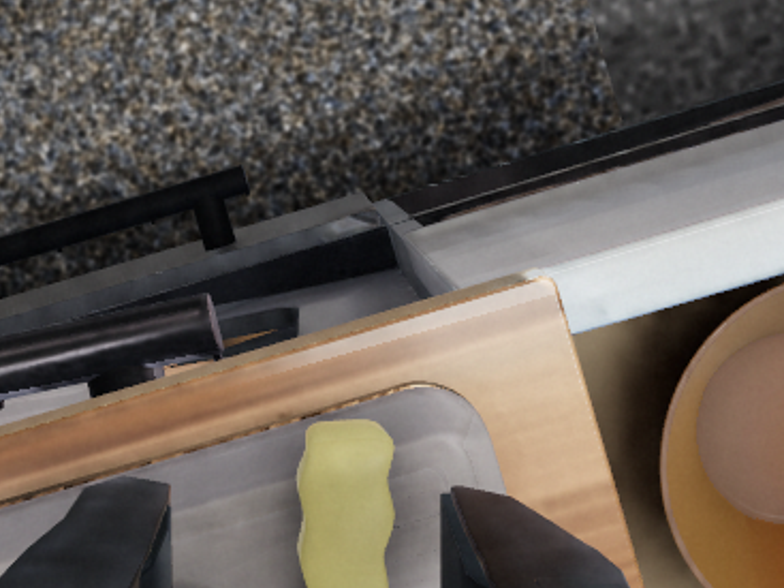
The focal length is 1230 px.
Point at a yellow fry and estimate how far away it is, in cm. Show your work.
Location: (366, 516)
Endpoints: (299, 539), (388, 539)
Apparent size = 388 − 299 = 89 px
Real size ≈ 1.4 cm
Depth = focal length × real size / apparent size = 1230 × 1.4 / 89 = 19.3 cm
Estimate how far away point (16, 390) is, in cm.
27.5
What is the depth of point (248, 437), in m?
0.211
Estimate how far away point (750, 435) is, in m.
0.303
